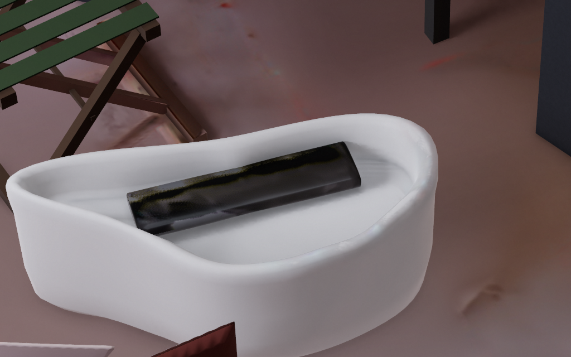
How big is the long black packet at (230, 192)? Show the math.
True size ≈ 32.8 cm
Endpoints: (132, 217), (354, 163)
Size in the image = √((354 − 132)² + (217 − 163)²) = 228 px
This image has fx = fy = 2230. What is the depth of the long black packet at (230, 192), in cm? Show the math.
Distance = focal length × true size / size in the image = 2230 × 32.8 / 228 = 320.8 cm
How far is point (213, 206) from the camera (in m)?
3.157
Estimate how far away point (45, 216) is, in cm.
312.9
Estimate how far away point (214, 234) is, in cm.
317.4
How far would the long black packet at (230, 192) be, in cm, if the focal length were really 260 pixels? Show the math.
Distance = focal length × true size / size in the image = 260 × 32.8 / 228 = 37.4 cm
